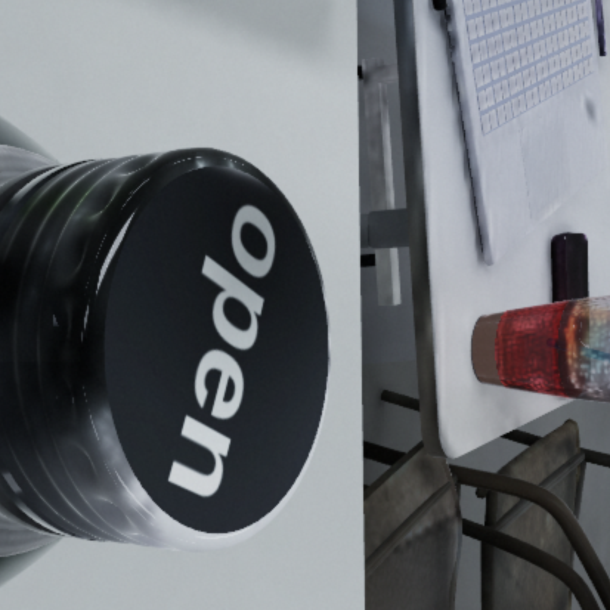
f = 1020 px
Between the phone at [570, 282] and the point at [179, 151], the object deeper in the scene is the phone at [570, 282].
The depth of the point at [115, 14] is 13.4 in.
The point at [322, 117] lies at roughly 17.7 in from the camera.
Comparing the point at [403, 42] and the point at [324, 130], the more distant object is the point at [403, 42].
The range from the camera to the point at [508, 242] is 34.4 in.
